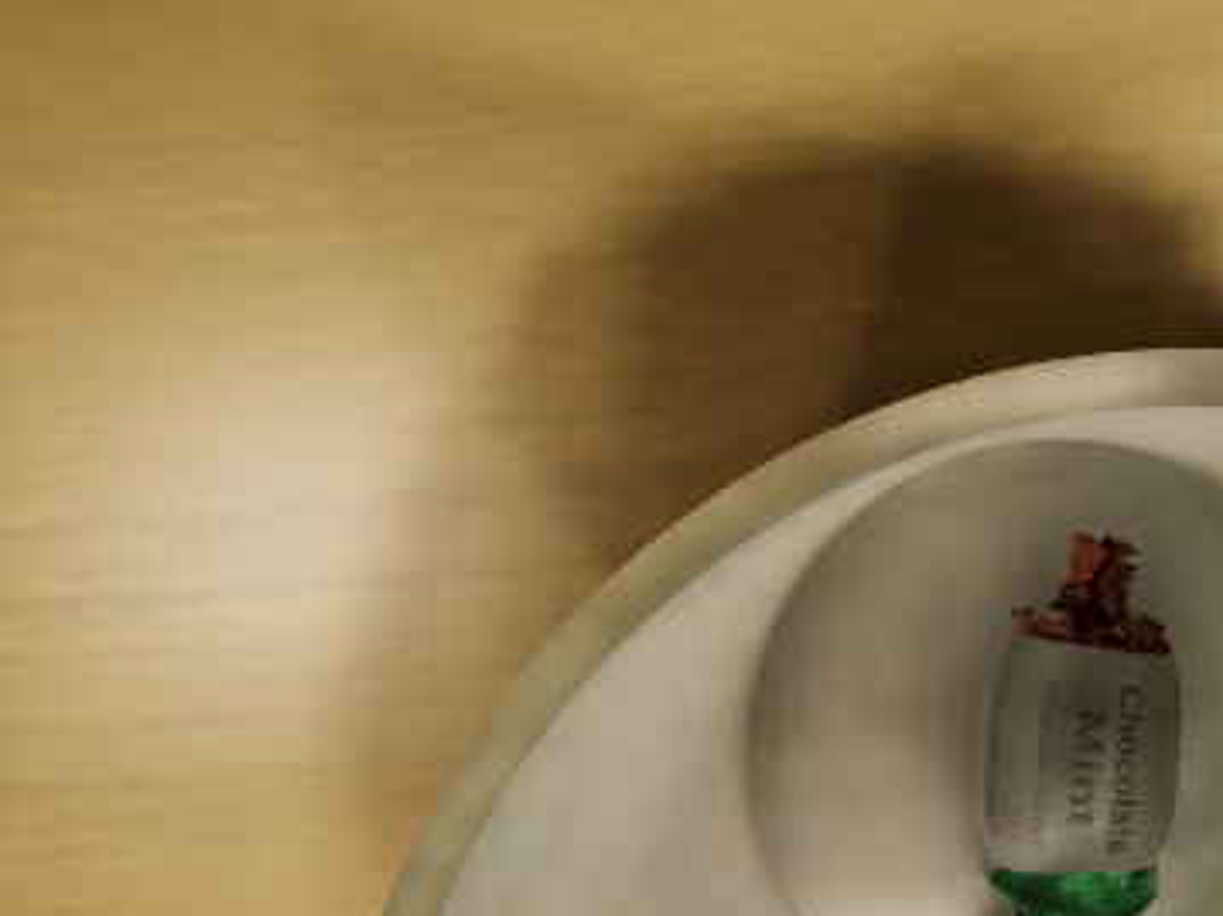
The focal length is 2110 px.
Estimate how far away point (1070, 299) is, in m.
0.213
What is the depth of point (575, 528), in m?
0.217
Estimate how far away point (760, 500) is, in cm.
10.6
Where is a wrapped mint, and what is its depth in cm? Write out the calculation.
Pixel: (1057, 873)
Edge pixels: (977, 755), (1181, 755)
Size in the image = 1181 − 977 = 204 px
Actual size ≈ 1.9 cm
Distance from the camera = focal length × actual size ÷ size in the image = 2110 × 1.9 ÷ 204 = 19.7 cm
